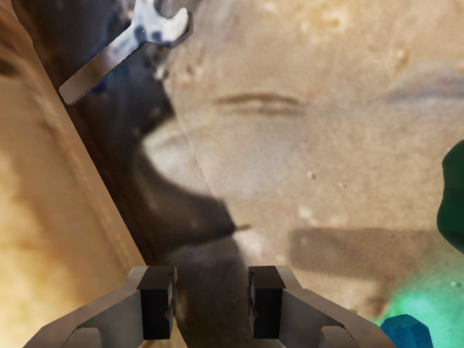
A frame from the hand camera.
1. Please identify which of the small open end wrench and point (x=89, y=300) is closest to the gripper fingertips.
My pick is point (x=89, y=300).
2. Quick sanity check: is point (x=161, y=19) closer than 10 centimeters to the end effector tips?
no
